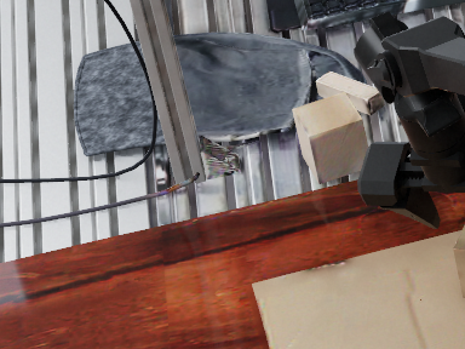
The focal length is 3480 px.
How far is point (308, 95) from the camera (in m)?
3.697
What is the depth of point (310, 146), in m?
3.558
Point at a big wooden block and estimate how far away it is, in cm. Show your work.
Position in the image: (322, 131)
Endpoints: (319, 99), (345, 175)
Size in the image = sqrt((345 - 319)^2 + (175 - 99)^2) = 80 px
Actual size ≈ 8.4 cm
Depth = focal length * actual size / size in the image = 3480 * 8.4 / 80 = 365.4 cm
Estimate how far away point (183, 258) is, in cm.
352.6
